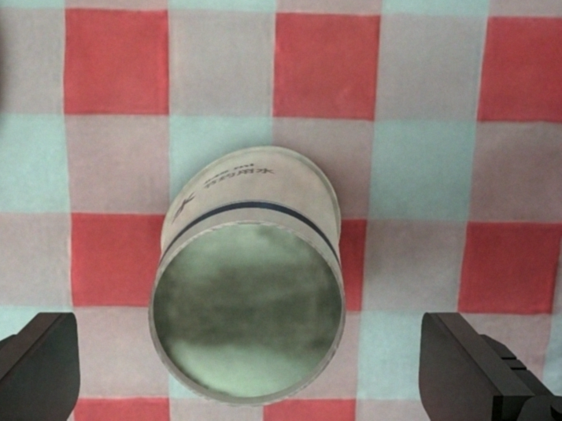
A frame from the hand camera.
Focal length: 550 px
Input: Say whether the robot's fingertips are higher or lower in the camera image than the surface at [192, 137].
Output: lower
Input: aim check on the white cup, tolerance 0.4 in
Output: nope
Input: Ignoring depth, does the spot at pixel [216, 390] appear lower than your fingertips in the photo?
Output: yep
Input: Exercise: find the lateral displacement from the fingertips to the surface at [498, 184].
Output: 3.9 in to the right
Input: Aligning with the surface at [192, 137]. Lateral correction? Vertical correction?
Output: 1.0 in to the left, then 1.6 in up
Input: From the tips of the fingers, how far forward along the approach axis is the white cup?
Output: 0.8 in
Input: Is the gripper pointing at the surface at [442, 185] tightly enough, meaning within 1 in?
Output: nope
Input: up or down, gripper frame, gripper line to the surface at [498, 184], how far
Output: 0.9 in up
